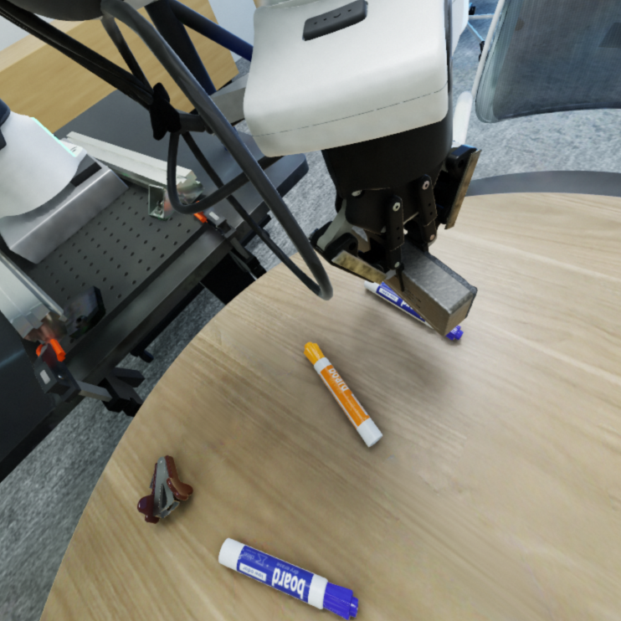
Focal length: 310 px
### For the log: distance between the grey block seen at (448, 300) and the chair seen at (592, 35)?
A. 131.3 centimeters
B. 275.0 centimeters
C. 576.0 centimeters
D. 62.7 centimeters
D. 62.7 centimeters

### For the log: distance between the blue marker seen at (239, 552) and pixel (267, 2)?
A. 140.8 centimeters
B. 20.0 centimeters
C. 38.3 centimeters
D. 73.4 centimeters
C. 38.3 centimeters

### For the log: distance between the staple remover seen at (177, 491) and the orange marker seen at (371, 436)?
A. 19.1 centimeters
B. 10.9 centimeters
A. 19.1 centimeters

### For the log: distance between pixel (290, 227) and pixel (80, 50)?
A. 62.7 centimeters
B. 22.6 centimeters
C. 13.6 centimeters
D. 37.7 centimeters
C. 13.6 centimeters

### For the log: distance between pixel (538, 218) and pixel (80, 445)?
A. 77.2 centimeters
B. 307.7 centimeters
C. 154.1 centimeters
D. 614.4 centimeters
C. 154.1 centimeters

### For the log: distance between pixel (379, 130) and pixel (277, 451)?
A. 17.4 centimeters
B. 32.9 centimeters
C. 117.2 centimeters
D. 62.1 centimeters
B. 32.9 centimeters

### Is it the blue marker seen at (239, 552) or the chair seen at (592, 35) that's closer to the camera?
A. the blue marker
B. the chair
A. the blue marker

